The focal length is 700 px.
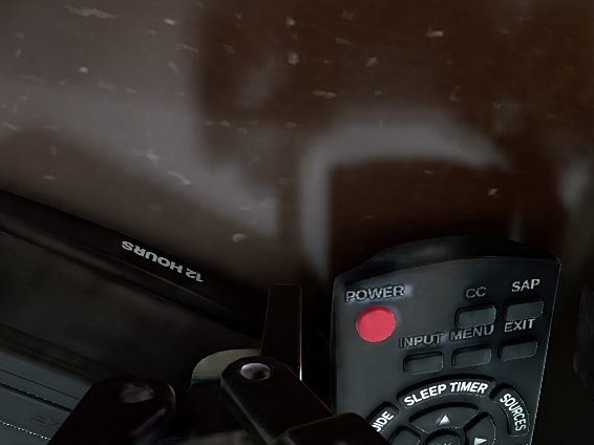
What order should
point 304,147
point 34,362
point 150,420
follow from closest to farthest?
point 150,420
point 34,362
point 304,147

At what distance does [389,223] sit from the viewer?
16.6cm

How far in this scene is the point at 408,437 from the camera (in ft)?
0.537

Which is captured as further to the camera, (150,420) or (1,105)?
(1,105)

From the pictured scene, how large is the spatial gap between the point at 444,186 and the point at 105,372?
8.4 centimetres

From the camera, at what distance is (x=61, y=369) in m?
0.137

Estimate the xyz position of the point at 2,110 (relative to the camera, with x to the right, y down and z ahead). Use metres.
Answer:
(-0.063, -0.024, 0.152)

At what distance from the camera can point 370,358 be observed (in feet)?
0.499

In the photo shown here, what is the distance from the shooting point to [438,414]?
16.1 cm

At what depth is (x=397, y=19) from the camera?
0.462ft

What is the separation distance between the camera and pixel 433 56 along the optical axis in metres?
0.145

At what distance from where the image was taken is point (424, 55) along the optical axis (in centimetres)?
14.5

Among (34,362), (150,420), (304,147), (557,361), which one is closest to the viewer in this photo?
(150,420)

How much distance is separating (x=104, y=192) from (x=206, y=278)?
1.22 inches

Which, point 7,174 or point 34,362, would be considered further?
point 7,174

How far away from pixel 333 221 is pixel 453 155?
0.032 metres

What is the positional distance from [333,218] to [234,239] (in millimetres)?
24

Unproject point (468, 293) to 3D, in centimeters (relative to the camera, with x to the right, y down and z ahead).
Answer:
(3.6, 1.5, 14.7)

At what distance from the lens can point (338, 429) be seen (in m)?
0.091

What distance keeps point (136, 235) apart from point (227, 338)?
0.033 meters

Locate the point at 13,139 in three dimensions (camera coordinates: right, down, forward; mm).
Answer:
(-63, -18, 155)

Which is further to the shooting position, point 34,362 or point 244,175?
point 244,175

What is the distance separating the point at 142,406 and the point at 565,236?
0.362 feet
